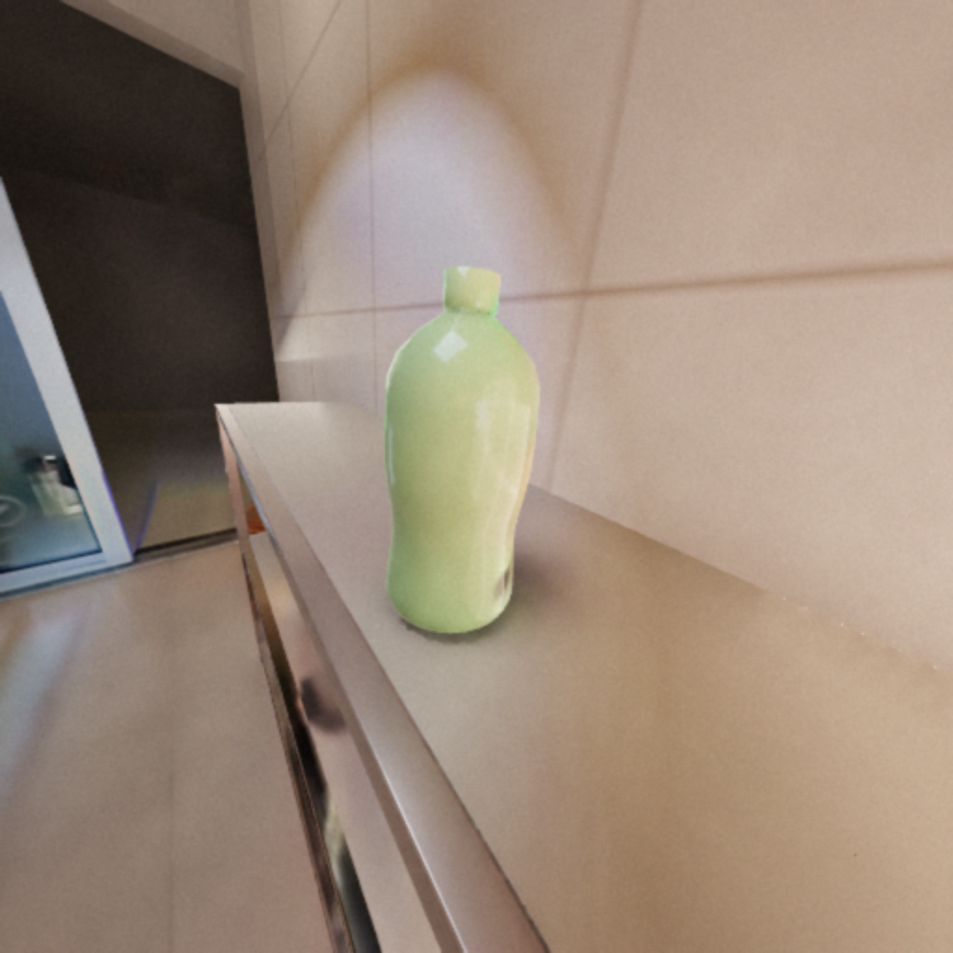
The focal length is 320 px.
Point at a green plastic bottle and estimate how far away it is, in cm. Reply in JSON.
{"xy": [471, 475], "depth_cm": 17.1}
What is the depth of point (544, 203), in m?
0.409
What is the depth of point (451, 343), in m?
0.160
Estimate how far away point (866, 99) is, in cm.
21.8
